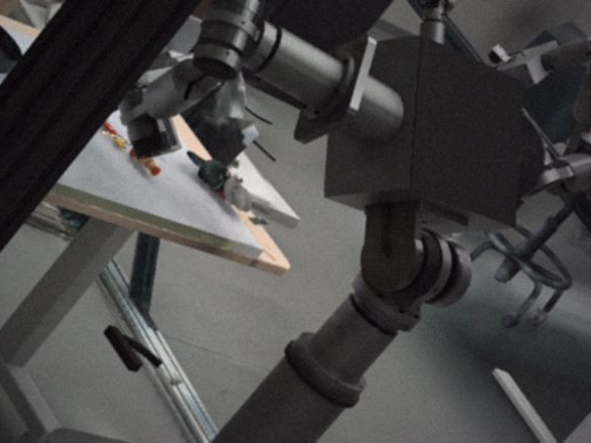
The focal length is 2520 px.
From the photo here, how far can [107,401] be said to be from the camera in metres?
5.20

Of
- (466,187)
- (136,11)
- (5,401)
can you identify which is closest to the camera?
(136,11)

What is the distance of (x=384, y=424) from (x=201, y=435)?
959mm

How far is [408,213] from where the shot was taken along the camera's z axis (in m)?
3.91

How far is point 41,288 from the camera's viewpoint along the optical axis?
15.749 feet

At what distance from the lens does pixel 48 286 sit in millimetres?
4789

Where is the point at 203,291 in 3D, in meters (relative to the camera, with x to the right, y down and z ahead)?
(-0.220, 0.169, 6.049)

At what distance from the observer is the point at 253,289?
6288 millimetres

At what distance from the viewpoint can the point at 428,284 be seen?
12.892 ft

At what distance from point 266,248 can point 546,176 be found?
582 millimetres

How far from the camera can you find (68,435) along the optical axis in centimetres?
419.3

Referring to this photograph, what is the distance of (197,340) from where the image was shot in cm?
578.1

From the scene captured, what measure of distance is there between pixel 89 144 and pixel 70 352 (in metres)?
0.97

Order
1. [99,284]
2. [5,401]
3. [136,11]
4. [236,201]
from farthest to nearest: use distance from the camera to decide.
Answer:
[99,284] > [5,401] > [236,201] > [136,11]

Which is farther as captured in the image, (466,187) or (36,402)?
(36,402)

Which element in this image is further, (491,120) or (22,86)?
(491,120)

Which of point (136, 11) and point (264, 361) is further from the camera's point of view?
point (264, 361)

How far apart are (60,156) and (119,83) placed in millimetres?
103

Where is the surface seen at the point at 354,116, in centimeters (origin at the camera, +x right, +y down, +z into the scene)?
(8.8, -15.8, 378.2)

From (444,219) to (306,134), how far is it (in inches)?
10.75

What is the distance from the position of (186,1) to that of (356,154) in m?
1.35

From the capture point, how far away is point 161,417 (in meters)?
5.32

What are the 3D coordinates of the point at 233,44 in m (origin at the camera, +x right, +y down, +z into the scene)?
(-0.092, -0.262, 3.737)
